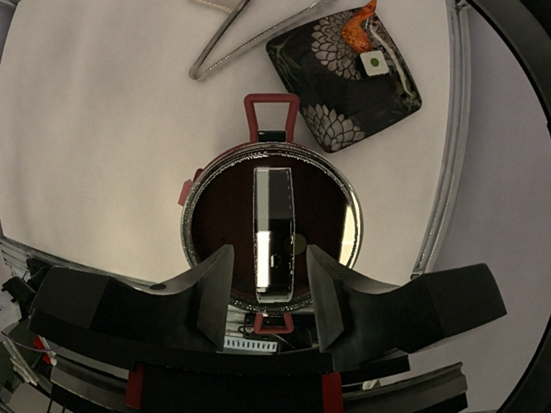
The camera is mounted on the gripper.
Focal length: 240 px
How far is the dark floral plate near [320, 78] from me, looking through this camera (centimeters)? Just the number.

31.4

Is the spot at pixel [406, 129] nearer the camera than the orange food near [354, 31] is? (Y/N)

N

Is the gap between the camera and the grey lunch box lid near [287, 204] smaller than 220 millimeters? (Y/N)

Y

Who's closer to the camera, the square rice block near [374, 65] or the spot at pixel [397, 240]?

square rice block near [374, 65]

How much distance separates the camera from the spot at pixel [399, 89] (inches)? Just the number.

12.3

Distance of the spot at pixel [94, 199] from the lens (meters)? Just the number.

0.358

